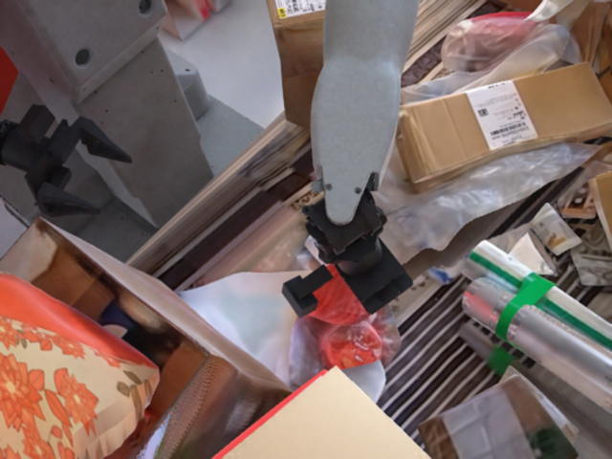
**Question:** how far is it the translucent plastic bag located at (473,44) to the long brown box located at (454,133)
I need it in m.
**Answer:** 0.240 m

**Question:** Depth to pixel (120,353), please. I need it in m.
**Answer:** 0.721 m

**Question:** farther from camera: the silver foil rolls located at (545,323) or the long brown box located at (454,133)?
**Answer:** the long brown box

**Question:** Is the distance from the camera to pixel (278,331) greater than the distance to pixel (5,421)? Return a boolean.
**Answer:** true

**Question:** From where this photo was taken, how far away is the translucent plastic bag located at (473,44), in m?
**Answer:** 1.187 m

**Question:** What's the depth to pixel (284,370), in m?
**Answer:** 1.018 m

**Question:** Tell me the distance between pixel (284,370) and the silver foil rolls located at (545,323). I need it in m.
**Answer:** 0.374 m

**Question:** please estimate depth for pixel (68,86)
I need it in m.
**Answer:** 0.996 m

